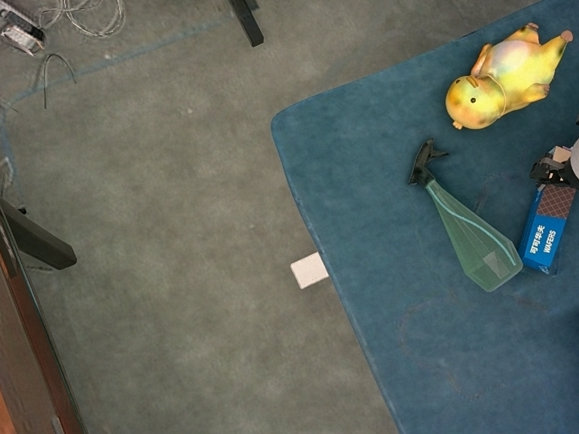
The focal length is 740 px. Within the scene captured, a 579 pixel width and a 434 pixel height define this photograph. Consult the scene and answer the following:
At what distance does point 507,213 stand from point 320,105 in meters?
0.373

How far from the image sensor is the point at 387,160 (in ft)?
4.139

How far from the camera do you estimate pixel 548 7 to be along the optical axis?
1.339 metres

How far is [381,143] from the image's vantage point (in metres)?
1.268

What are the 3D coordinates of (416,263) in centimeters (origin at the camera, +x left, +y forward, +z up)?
(-21.3, 122.4, -7.8)

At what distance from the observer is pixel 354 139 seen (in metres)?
1.267

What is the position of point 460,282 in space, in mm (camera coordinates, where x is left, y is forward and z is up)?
(-285, 1220, -109)

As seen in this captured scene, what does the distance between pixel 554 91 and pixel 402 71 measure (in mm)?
276

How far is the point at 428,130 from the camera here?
50.26 inches

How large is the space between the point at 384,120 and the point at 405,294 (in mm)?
305

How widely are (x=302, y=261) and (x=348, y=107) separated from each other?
71.4 cm

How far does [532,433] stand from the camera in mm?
1170

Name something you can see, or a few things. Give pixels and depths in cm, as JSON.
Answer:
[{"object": "green spray bottle", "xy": [502, 257], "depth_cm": 114.7}, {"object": "yellow toy", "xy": [494, 93], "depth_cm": 121.5}]

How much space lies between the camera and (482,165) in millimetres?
1267

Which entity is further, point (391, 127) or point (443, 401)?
point (391, 127)

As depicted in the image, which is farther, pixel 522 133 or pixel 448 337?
pixel 522 133

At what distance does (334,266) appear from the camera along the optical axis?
1217 mm
